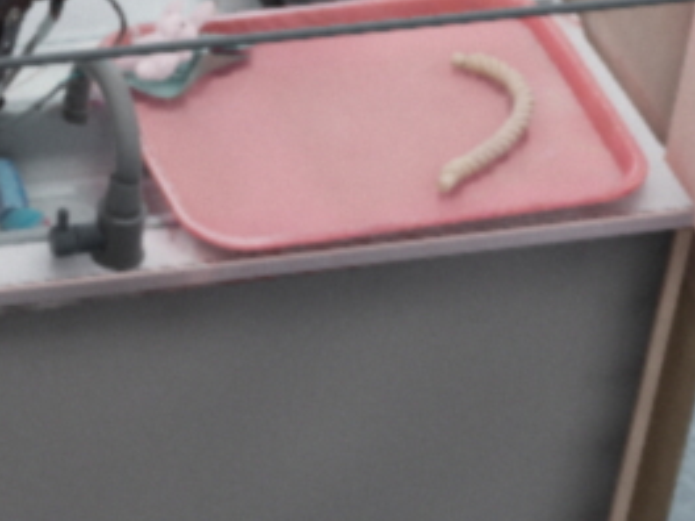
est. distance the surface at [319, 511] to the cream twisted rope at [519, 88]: 0.4 m
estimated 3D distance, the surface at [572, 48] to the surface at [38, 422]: 0.6 m
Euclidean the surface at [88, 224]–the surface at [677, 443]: 0.6 m
